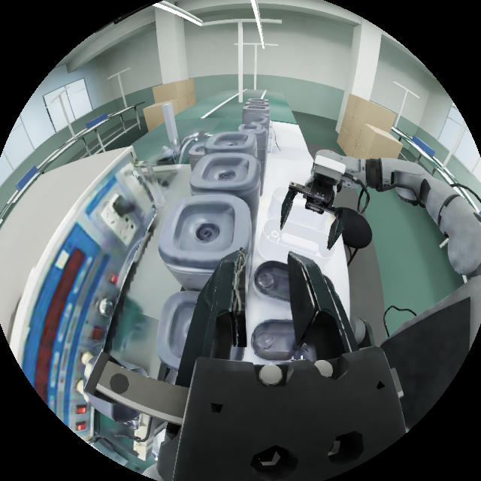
* **delta to the surface at (212, 201) (gripper frame):** left by 4.6 cm, up by 0.9 cm, forward by 6.7 cm
* **shift to point the gripper at the surface at (278, 337):** right by 5.4 cm, down by 25.8 cm
* **side shift to align with the surface at (116, 316):** left by 22.1 cm
* **axial distance tip to the surface at (116, 316):** 2.8 cm
* **Up/down (gripper camera) from the gripper axis to the surface at (116, 316):** down
* **end effector approach offset of the surface at (278, 337):** 8.4 cm
